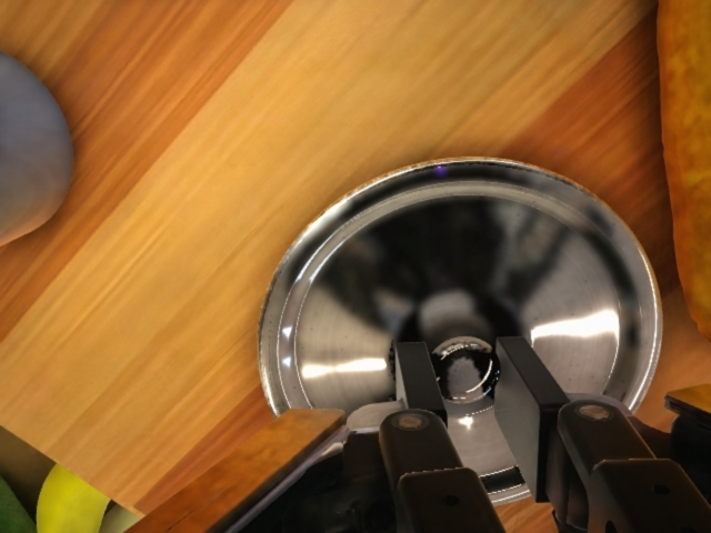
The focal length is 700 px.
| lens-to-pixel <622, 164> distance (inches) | 6.7 |
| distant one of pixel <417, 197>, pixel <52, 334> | pixel <52, 334> |
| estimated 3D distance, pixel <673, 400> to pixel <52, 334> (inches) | 6.0 |
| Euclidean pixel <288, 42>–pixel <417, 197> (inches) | 1.8 |
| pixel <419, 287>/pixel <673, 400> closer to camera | pixel <673, 400> |
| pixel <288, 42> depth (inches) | 6.3 |
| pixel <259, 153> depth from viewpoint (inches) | 6.7 |
